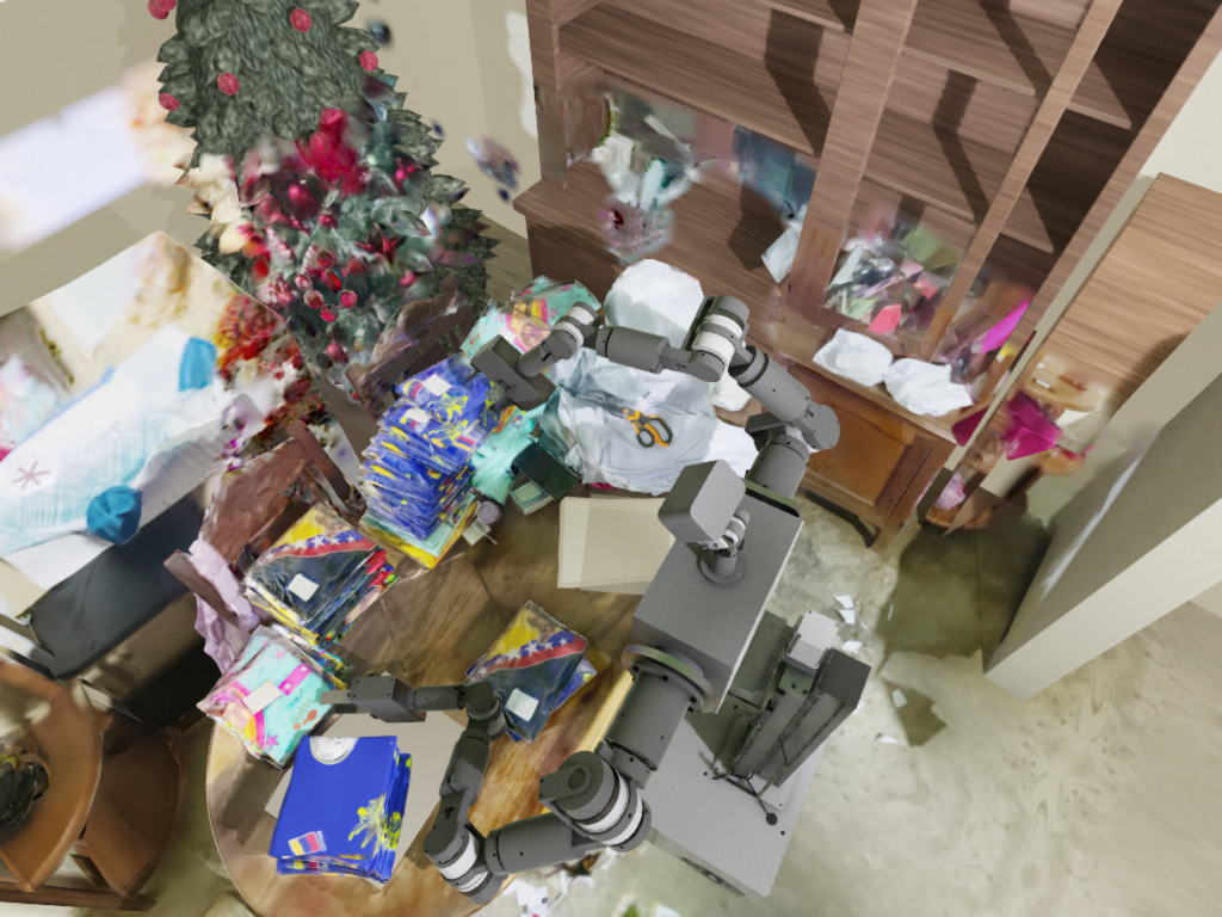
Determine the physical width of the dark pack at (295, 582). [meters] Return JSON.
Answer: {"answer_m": 0.20}
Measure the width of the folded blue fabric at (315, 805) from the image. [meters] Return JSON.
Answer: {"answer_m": 0.17}
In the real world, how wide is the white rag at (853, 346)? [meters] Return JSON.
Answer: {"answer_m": 0.13}
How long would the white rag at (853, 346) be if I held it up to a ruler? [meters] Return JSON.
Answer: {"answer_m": 0.19}
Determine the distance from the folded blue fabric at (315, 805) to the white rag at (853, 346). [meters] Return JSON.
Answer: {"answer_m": 1.70}
